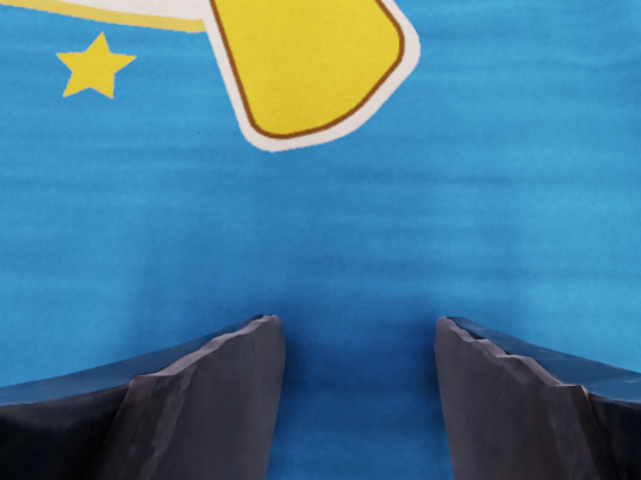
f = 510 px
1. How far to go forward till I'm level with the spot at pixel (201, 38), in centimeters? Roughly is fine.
8
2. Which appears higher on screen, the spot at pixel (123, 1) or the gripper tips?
the spot at pixel (123, 1)
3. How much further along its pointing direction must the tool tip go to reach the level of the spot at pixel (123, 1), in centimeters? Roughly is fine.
9
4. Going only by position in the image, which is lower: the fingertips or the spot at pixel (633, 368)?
the spot at pixel (633, 368)
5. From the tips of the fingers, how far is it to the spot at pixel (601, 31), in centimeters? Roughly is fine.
10
